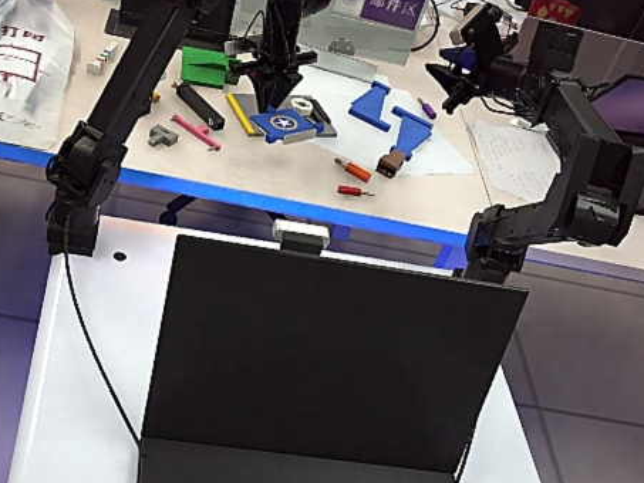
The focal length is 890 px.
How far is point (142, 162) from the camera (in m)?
1.436
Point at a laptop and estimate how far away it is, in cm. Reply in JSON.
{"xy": [322, 375], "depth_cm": 97.6}
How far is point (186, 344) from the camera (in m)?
0.944
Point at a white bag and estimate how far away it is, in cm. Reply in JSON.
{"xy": [13, 77], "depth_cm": 148.4}
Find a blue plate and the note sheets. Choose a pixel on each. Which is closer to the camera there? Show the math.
Blue plate: at (273, 124), depth: about 144.8 cm
Note sheets: at (521, 164), depth: about 170.1 cm
Depths: 144.8 < 170.1
Answer: blue plate
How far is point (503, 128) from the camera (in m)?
1.794
